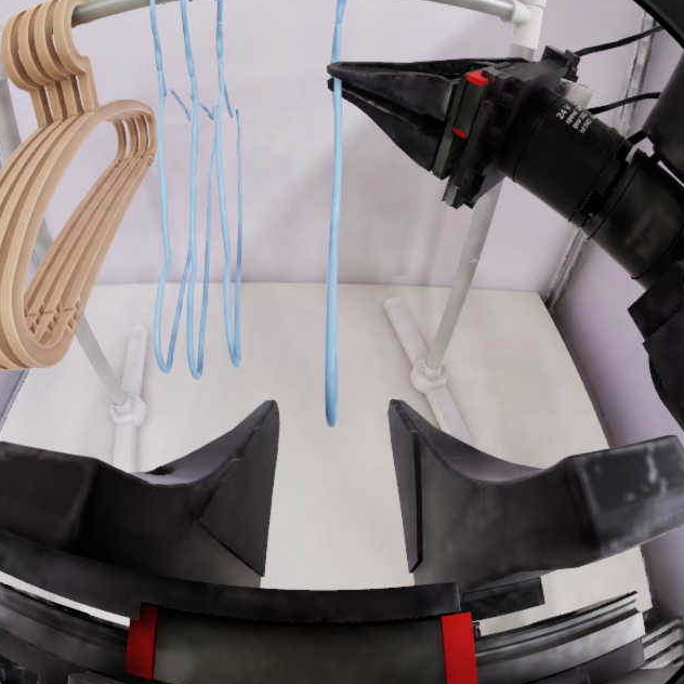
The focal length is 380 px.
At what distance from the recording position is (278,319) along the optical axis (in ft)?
2.307

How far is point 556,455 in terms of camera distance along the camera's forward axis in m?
0.532

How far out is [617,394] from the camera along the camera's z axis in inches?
22.80

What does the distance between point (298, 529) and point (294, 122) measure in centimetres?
59.9

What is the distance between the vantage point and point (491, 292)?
0.795m

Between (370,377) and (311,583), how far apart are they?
33.9 centimetres

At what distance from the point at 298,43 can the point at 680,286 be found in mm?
562

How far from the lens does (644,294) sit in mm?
121

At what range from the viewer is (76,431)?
507mm

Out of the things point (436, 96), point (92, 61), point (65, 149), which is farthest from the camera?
point (92, 61)

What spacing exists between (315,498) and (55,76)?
547mm

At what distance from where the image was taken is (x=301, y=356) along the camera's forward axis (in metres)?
0.647

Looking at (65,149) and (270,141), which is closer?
(65,149)

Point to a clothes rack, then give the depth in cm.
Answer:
(426, 369), 59.2 cm

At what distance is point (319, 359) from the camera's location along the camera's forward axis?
0.644 meters

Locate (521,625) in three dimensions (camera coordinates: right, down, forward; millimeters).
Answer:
(236, 370, 359)

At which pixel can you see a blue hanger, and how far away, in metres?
(330, 423), 0.138 metres

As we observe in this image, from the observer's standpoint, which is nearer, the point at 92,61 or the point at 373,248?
the point at 92,61

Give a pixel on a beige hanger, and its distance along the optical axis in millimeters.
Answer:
(38, 204), 165 millimeters

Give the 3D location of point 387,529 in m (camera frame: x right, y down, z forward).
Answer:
(0.062, 0.248, 0.456)
